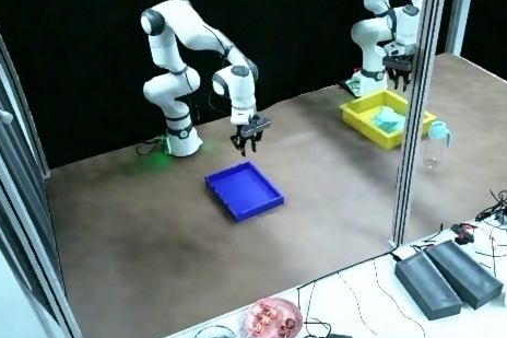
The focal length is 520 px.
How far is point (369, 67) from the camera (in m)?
2.626
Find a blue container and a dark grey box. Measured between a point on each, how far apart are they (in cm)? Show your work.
Blue container: pixel (228, 186), depth ≈ 229.1 cm
Dark grey box: pixel (469, 275), depth ≈ 173.1 cm
Gap in the image plane ≈ 85.7 cm
Depth gap = 229.1 - 173.1 = 56.0 cm
Total distance = √(gap in the image plane² + depth gap²) = √(85.7² + 56.0²) = 102.4 cm
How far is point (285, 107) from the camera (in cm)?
276.6
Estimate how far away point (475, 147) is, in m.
2.344
